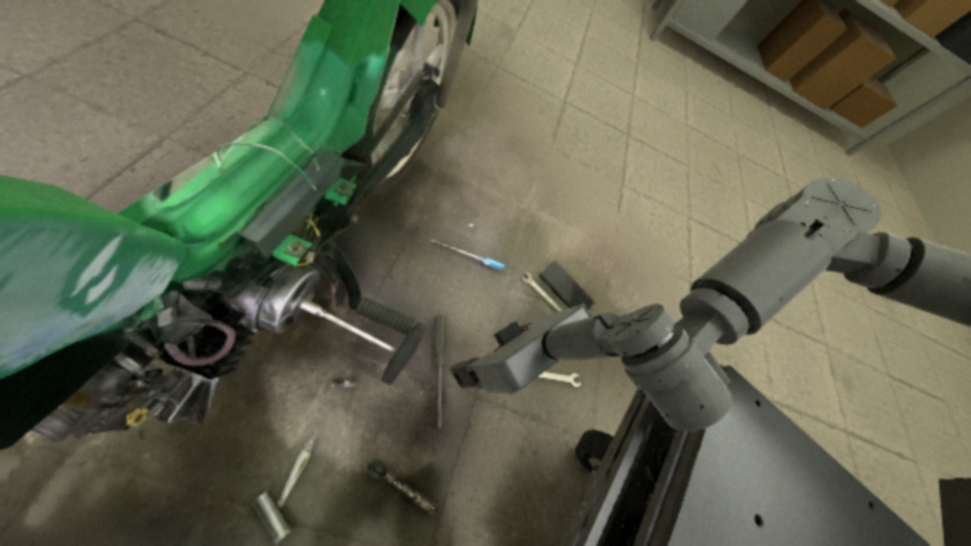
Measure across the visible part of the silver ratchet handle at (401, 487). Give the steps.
Actual size: about 15.4 cm
Edges: (368, 461), (434, 514)
Apparent size = sqrt((434 - 368)^2 + (514 - 461)^2) = 85 px
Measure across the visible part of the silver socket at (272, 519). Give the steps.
Actual size: about 7.6 cm
Edges: (259, 496), (284, 538)
Apparent size = sqrt((284 - 259)^2 + (538 - 496)^2) = 49 px
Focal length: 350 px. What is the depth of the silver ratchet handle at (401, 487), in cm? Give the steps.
Depth = focal length * actual size / apparent size = 350 * 15.4 / 85 = 63.4 cm
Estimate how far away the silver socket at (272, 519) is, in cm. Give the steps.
Depth = focal length * actual size / apparent size = 350 * 7.6 / 49 = 54.3 cm
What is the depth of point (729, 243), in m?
1.331
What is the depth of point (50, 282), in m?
0.192
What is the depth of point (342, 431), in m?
0.669
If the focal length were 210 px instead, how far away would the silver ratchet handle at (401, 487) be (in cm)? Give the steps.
Depth = focal length * actual size / apparent size = 210 * 15.4 / 85 = 38.0 cm
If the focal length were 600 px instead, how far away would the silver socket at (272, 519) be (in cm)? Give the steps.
Depth = focal length * actual size / apparent size = 600 * 7.6 / 49 = 93.1 cm
